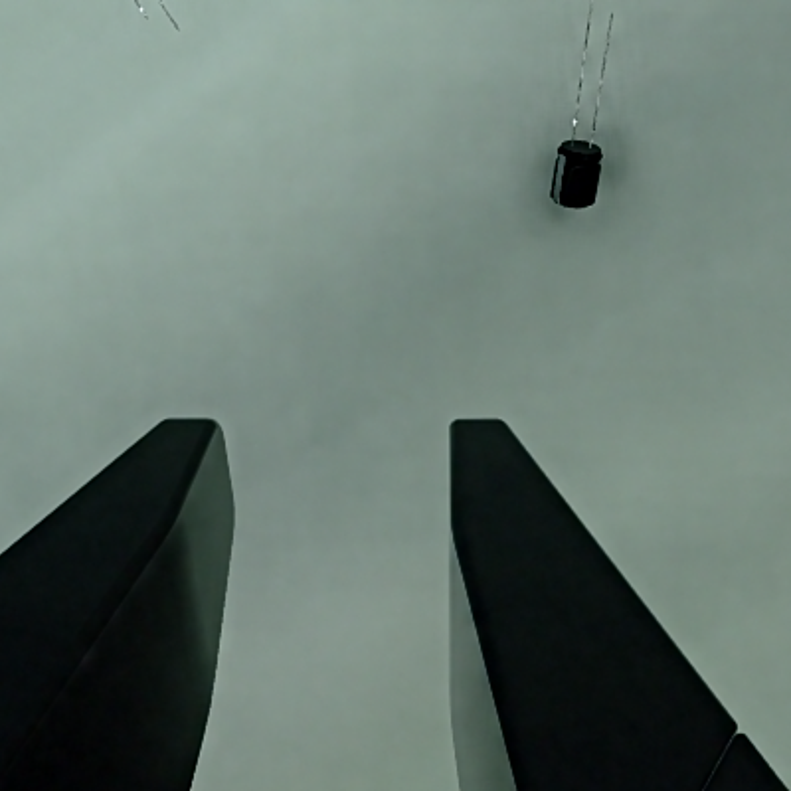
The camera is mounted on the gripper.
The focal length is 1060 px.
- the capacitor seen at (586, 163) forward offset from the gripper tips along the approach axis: 0.070 m
